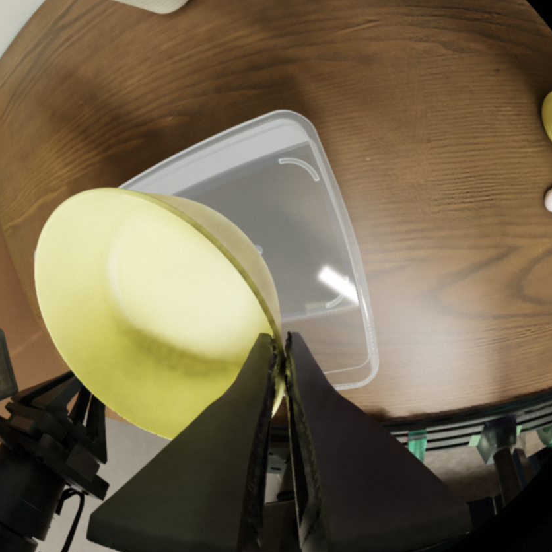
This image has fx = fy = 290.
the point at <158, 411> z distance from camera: 13.4 cm.
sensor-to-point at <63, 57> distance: 24.6 cm.
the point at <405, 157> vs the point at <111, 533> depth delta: 19.1 cm.
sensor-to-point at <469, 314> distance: 24.7 cm.
